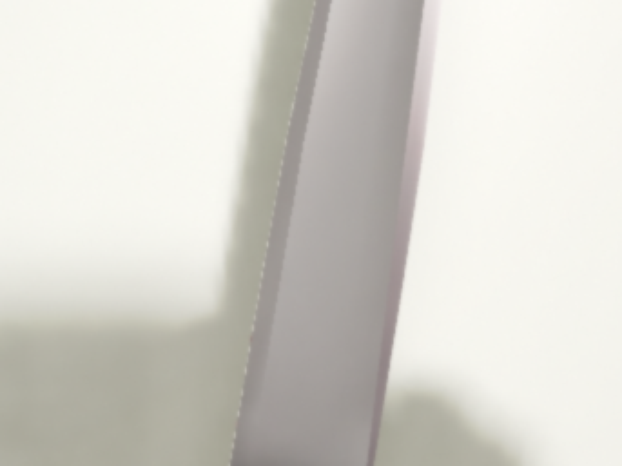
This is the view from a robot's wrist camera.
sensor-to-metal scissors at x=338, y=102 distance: 8.2 cm
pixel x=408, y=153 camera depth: 8.4 cm
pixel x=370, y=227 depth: 8.5 cm
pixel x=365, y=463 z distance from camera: 9.1 cm
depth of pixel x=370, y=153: 8.3 cm
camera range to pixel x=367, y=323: 8.8 cm
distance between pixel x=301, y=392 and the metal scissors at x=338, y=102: 2.3 cm
